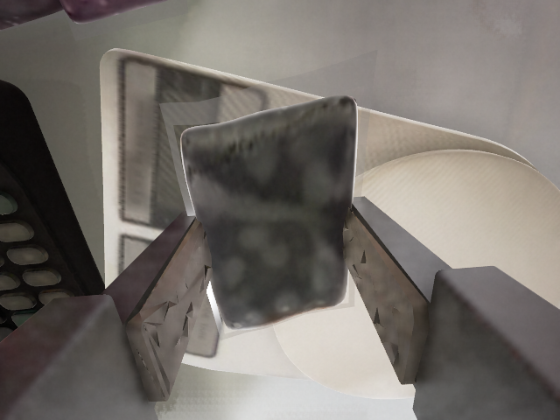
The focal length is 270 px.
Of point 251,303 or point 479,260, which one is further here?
point 479,260

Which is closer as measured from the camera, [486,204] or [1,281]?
[486,204]

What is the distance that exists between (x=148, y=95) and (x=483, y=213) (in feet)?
0.452

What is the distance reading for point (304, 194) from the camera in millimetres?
60

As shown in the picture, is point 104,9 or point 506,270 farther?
point 506,270

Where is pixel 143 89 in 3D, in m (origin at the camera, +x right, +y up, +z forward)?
(-0.050, 0.044, 0.098)

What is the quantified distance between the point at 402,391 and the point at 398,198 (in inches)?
4.71

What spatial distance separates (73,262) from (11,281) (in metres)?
0.030

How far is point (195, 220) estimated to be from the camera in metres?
0.065

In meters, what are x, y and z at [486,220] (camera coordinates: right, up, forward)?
(0.084, -0.004, 0.110)

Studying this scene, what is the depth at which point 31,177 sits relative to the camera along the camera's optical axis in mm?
116

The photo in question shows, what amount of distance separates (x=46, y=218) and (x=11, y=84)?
5.8 centimetres

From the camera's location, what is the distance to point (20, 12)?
0.318 feet

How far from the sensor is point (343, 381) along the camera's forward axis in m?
0.146

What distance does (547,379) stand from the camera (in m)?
0.019

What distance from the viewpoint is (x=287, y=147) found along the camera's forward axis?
0.185 feet

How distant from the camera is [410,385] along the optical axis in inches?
5.93
